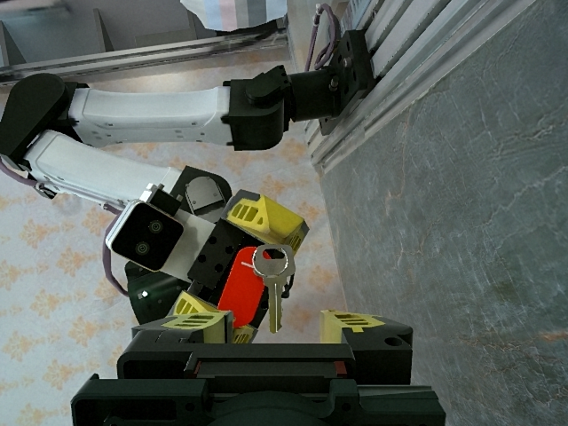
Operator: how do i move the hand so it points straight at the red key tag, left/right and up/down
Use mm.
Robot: Needs 18 mm to the left and 8 mm up to point at the red key tag.
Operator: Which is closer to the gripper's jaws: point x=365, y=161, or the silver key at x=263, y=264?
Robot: Nearer: the silver key at x=263, y=264
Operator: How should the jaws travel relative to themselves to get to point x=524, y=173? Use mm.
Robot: Looks like 151 mm to the right, 75 mm up and 48 mm forward.
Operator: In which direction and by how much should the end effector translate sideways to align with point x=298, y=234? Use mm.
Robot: It comes to 14 mm to the right.
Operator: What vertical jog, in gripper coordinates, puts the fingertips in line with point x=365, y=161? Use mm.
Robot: In gripper coordinates, the vertical correction needed to align with point x=365, y=161 is 67 mm up.
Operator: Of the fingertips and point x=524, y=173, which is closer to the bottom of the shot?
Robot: The fingertips are nearer the bottom of the shot than point x=524, y=173.
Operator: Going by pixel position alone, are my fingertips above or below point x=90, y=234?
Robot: The fingertips appear below point x=90, y=234 in the photo.
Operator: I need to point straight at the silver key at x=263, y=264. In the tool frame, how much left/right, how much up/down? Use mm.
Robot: Aligning the claw with the silver key at x=263, y=264 in the gripper's own frame takes 8 mm to the left and 24 mm up.
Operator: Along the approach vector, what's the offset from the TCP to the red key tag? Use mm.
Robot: 24 mm forward.
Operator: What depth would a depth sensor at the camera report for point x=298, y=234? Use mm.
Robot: It's roughly 264 mm from the lens.
